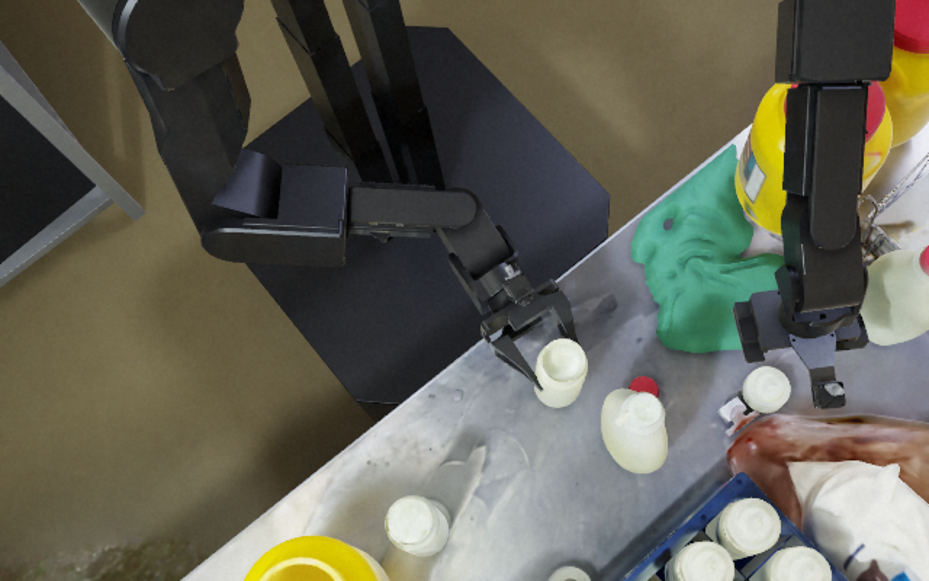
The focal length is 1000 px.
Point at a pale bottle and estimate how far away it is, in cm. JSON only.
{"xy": [558, 355], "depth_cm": 113.4}
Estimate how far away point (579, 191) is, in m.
1.876
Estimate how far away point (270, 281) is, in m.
1.868
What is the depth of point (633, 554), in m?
1.194
